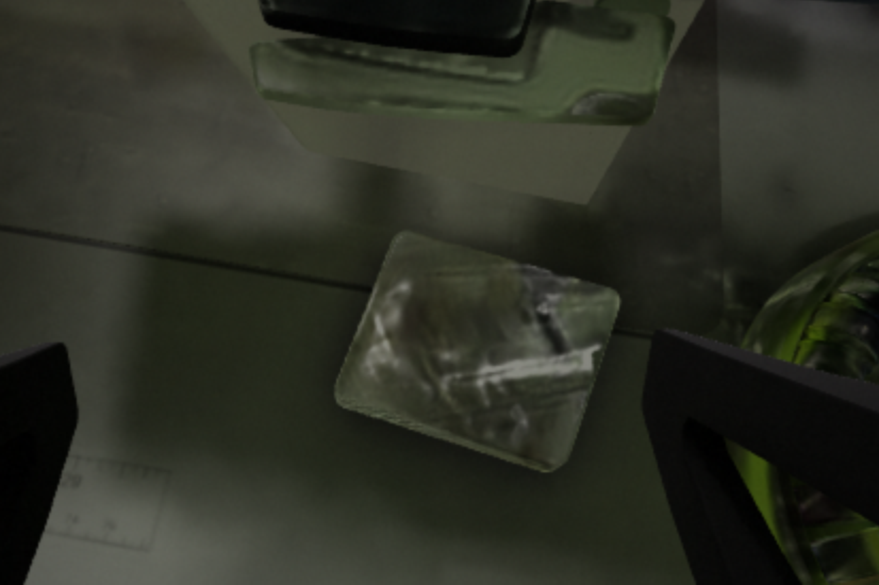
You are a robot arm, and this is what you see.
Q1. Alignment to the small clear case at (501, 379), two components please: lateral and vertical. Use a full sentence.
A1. Depth aside, aligning with the small clear case needs a move of 0.037 m right and 0.051 m down.

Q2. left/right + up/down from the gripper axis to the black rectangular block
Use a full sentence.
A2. In the wrist camera view, aligning the jaws with the black rectangular block takes a move of 0.021 m right and 0.044 m up.

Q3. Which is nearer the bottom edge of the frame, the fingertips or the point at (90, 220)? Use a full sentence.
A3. The fingertips are closer to the bottom edge than the point at (90, 220).

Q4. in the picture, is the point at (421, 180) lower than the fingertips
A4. No.

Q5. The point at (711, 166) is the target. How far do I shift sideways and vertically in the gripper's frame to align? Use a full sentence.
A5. The alignment correction needed for the point at (711, 166) in the gripper's frame is 0.112 m right and 0.012 m down.

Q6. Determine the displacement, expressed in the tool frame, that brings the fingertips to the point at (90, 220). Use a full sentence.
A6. Using the gripper's own axes, the move from the fingertips to the point at (90, 220) is 0.084 m left, 0.024 m down and 0.121 m forward.

